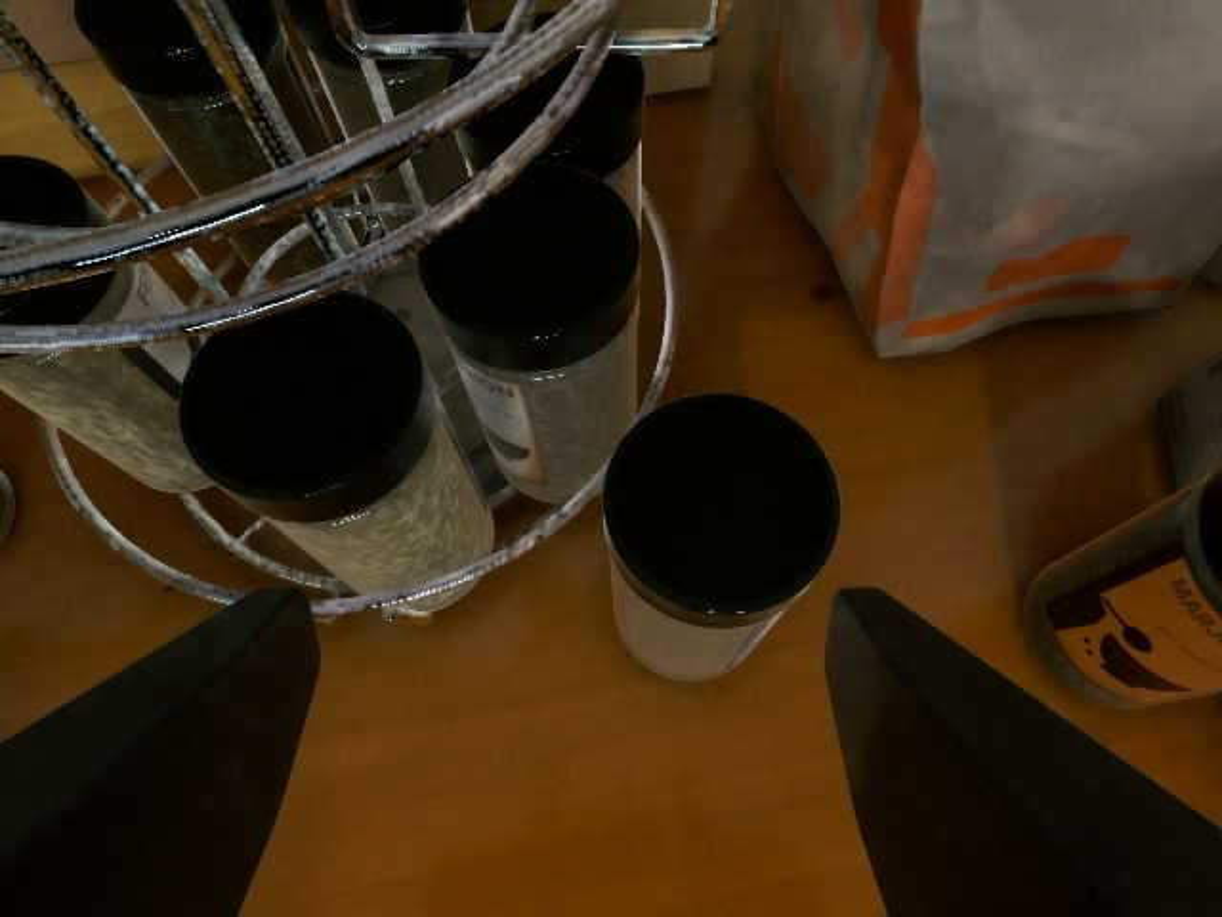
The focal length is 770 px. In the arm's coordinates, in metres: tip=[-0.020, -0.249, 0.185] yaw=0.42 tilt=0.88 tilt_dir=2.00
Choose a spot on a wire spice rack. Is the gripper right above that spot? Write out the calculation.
Wire spice rack: pixel (121, 249)
Going straight down, the gripper lands at: (606, 736)
Error right in the picture ≈ -0.038 m
Error up in the picture ≈ 0.027 m
Picture right, in the arm's axes = (cos(yaw), sin(yaw)) = (cos(0.42), sin(0.42)) = (0.913, 0.408)
Picture up, in the arm's axes = (-sin(yaw), cos(yaw)) = (-0.408, 0.913)
Move = error right × picture right + error up × picture up = -0.038 × (0.913, 0.408) + 0.027 × (-0.408, 0.913) = (-0.046, 0.009) m
Goal = tip + move = (-0.020, -0.249) + (-0.046, 0.009) = (-0.066, -0.240) m
Distance to move = √((-0.046)² + 0.009²) = 0.047 m
Lined up (within 0.02 m)? 0.047 ≥ 0.02, so no
